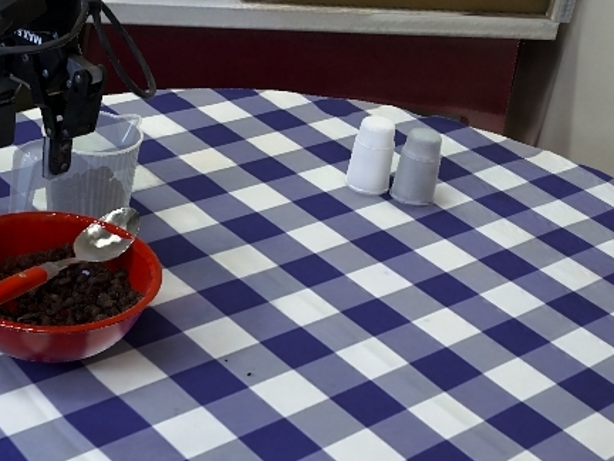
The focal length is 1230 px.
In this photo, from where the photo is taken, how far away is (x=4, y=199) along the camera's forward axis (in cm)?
108.9

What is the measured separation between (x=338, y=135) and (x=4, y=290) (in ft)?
1.756

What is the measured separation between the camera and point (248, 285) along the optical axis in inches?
40.54

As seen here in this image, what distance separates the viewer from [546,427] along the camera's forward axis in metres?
0.921

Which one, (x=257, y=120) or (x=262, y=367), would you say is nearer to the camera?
(x=262, y=367)

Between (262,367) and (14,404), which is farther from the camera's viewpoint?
(262,367)

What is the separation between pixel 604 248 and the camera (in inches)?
46.68

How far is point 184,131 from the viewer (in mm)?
1263

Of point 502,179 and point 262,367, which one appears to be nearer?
point 262,367

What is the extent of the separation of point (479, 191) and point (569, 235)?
0.348 feet

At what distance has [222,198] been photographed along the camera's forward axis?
3.783 ft

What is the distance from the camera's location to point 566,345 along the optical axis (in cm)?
102.5

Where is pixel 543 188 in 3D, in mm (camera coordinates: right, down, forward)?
(246, -44, 1280)

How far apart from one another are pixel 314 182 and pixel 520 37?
0.674 m

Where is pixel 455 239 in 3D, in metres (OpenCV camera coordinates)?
(0.139, 0.009, 1.154)

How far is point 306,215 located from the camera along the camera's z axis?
115.0cm
